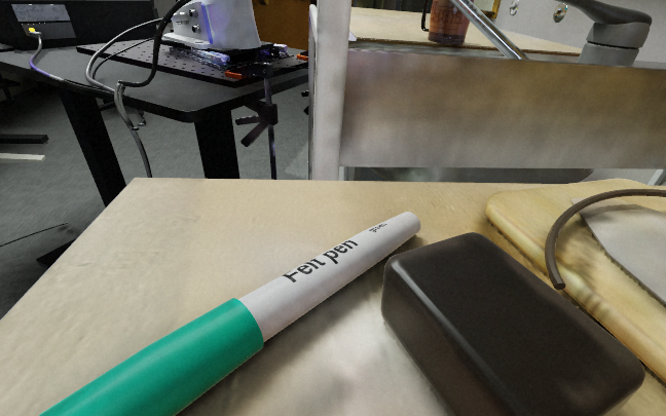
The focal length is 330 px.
<question>I'd like to know which is nearer the camera: the tap lever @ (605, 11) or the black charger @ (570, 377).
A. the tap lever B. the black charger</question>
<answer>B</answer>
<question>Find the depth of the surface at (656, 167).
A. 298 millimetres B. 143 millimetres</question>
<answer>A</answer>
<question>Give me the range from the camera to the surface at (130, 17).
A. 931 millimetres B. 1481 millimetres</question>
<answer>A</answer>
